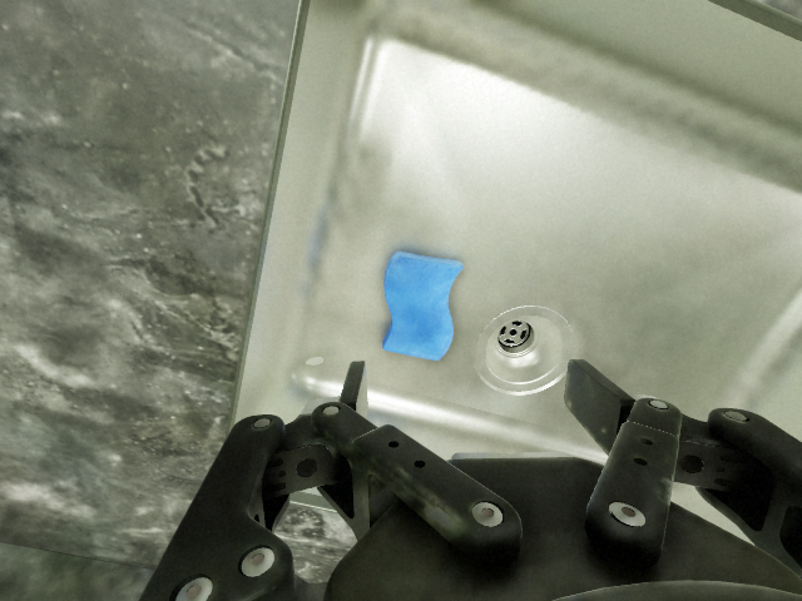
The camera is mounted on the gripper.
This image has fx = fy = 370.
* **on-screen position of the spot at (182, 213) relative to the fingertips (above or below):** above
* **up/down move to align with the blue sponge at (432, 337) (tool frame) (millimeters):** down 61
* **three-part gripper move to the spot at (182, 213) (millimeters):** left 153, up 68, forward 61
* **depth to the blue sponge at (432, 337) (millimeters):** 387
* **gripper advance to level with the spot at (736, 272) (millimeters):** 216
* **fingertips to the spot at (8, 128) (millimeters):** 265
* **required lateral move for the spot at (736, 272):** right
